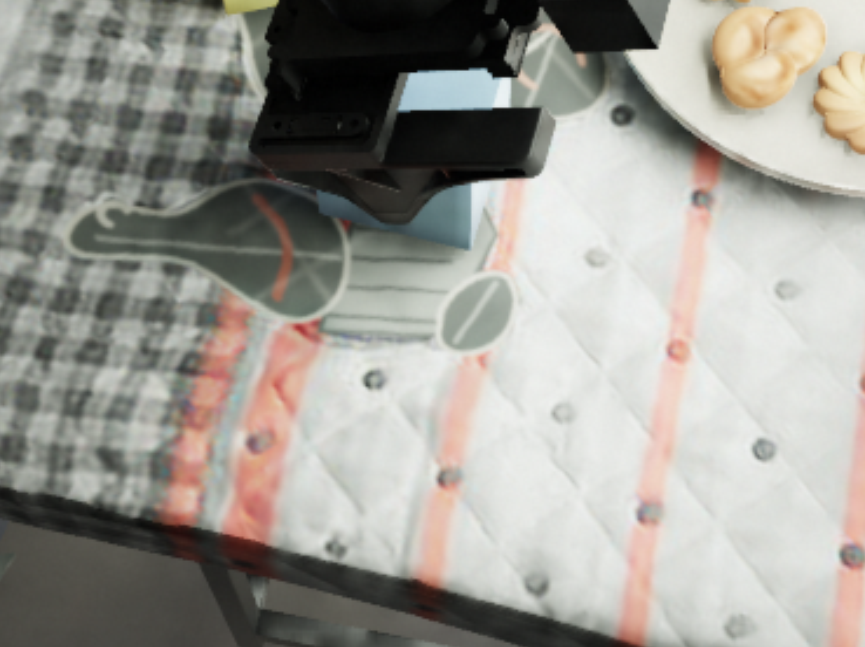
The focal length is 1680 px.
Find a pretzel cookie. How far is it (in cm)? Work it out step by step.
Pixel: (779, 57)
Endpoints: (712, 58), (818, 58)
Size in pixels = 818 - 712 = 106 px
Actual size ~ 3.9 cm
Distance from the camera = focal length * actual size / size in pixels = 1680 * 3.9 / 106 = 61.8 cm
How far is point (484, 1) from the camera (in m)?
0.512
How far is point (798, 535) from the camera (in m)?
0.573
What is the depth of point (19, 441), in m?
0.627
